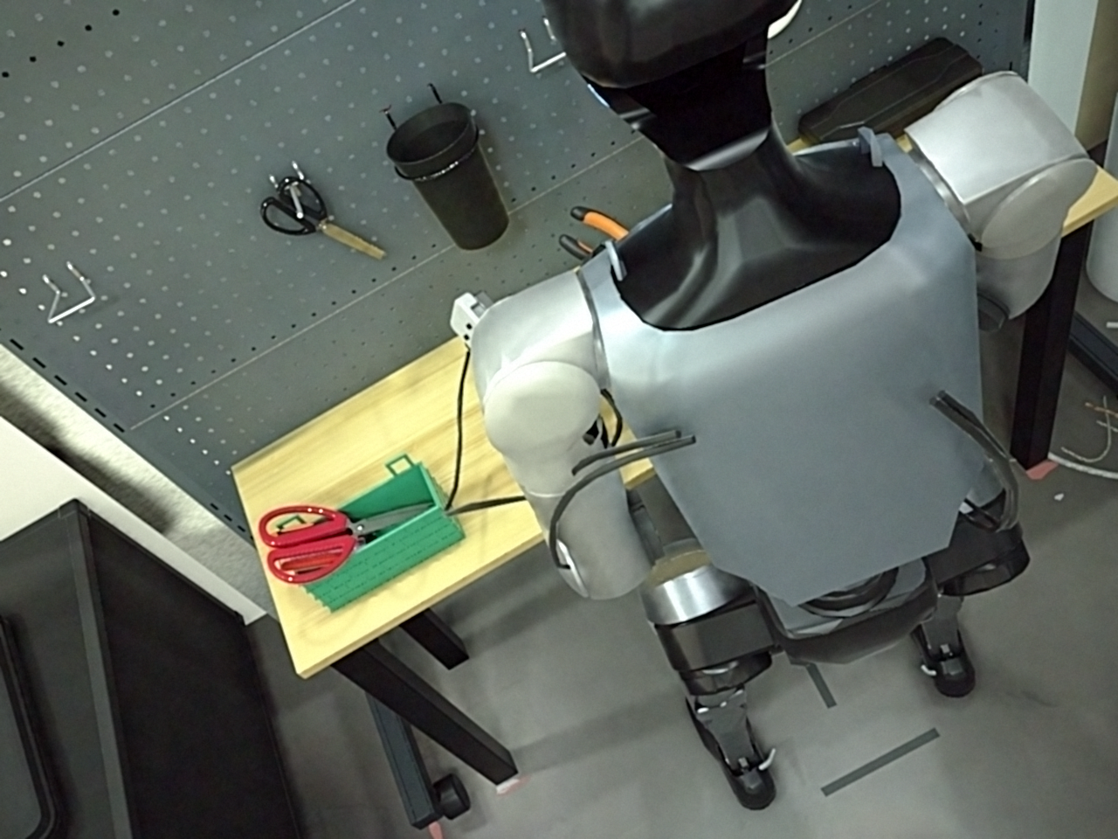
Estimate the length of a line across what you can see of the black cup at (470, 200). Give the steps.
True size ≈ 6.5 cm
Endpoints: (437, 220), (496, 185)
Size in pixels = √((496 - 437)² + (220 - 185)²) = 69 px
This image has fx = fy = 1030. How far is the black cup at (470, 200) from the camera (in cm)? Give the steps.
Distance from the camera = focal length · true size / size in pixels = 1030 · 6.5 / 69 = 97.0 cm
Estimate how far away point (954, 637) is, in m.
1.365
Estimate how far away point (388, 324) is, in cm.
116.2
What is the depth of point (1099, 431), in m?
1.554
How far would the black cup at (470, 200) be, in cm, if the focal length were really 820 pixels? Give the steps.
Distance from the camera = focal length · true size / size in pixels = 820 · 6.5 / 69 = 77.2 cm
